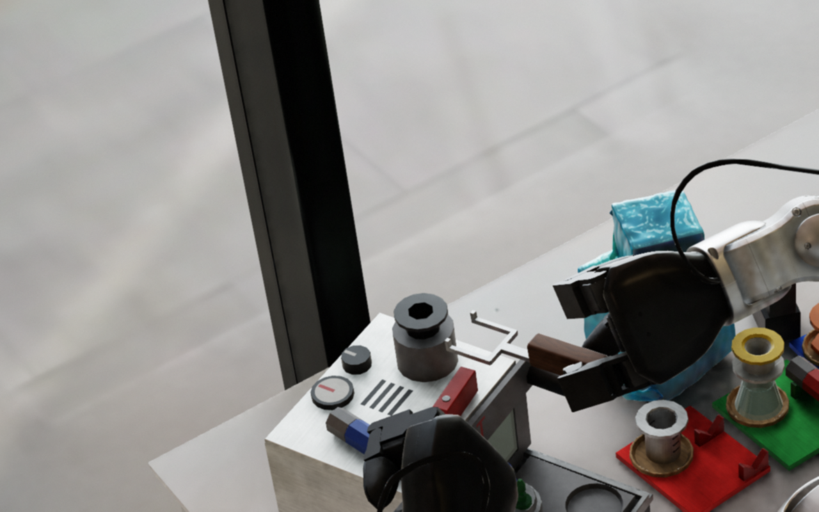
Operator: I want to know how far the yellow-rimmed vessel is from the camera.
Robot: about 178 cm
Operator: Give your best guess for how wide the beaker is.
Robot: about 4 cm
